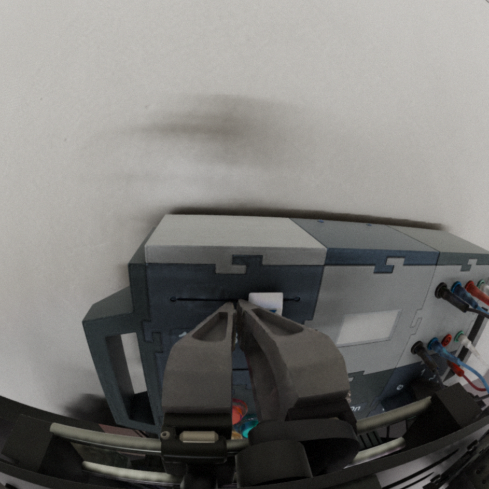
<question>How far left or right of the fingertips is the surface at column 312, row 195?</question>
<answer>Right by 0.076 meters</answer>
<question>How far left or right of the fingertips is the surface at column 340, row 78?</question>
<answer>Right by 0.101 meters</answer>
<question>How far left or right of the fingertips is the surface at column 213, row 196?</question>
<answer>Left by 0.009 meters</answer>
<question>How far forward, along the gripper's axis, is the surface at column 213, row 196 from the tips of the jaws?</question>
<answer>0.097 meters</answer>
<question>How much more must the gripper move forward for its fingers to be level with the surface at column 312, row 195?</question>
<answer>0.097 meters</answer>
<question>To have my jaws aim straight at the surface at column 340, row 78, which way in my camera view: up or down?</question>
<answer>Up</answer>
<question>Estimate how much forward motion is left before the fingertips come level with the surface at column 340, row 78.</question>
<answer>0.098 meters</answer>
<question>Looking at this wrist-camera photo, should the end effector go up or down to be pointed right at the surface at column 312, row 195?</question>
<answer>Up</answer>
